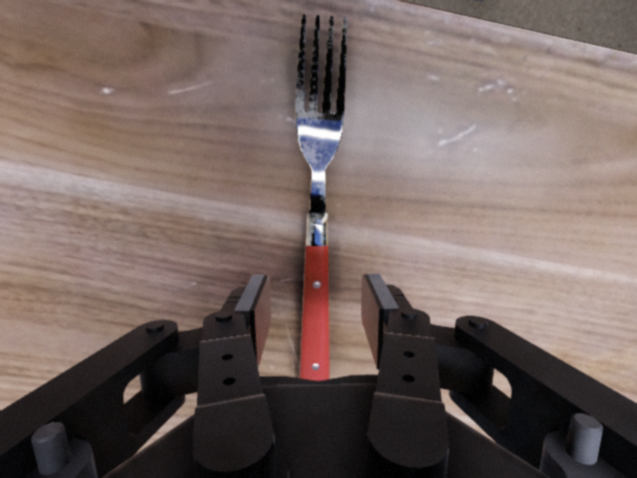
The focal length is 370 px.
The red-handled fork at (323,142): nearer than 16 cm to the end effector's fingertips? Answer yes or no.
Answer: yes
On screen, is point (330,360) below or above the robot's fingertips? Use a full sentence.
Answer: In the photo, point (330,360) is below the robot's fingertips.
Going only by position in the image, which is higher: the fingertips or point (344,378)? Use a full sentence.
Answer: In the image, the fingertips appear higher than point (344,378).
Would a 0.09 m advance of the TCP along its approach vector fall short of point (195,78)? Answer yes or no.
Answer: no
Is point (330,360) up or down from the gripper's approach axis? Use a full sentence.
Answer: In the gripper frame, the vertical direction toward point (330,360) is down.
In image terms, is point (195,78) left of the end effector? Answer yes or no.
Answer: yes
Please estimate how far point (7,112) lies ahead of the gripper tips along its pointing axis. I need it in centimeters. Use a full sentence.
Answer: The remaining forward travel before the fingers are even with point (7,112) is 5.3 cm.
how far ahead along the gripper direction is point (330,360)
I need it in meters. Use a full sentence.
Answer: Along the gripper's pointing direction, point (330,360) lies ahead of the fingertips by 0.054 m.
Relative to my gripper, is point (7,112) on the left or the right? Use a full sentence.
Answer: For alignment with point (7,112), the direction of travel is left.
